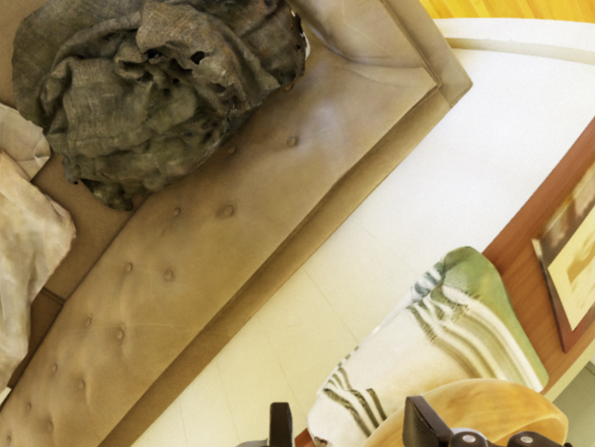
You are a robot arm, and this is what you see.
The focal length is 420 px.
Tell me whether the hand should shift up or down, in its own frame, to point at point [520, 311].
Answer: Down.
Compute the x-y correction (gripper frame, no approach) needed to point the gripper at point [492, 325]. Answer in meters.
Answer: 0.208 m right and 0.026 m down.
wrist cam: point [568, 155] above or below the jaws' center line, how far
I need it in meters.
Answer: 0.169 m up.
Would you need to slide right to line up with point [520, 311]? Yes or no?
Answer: Yes.
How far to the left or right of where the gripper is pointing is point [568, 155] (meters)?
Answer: 0.311 m right.
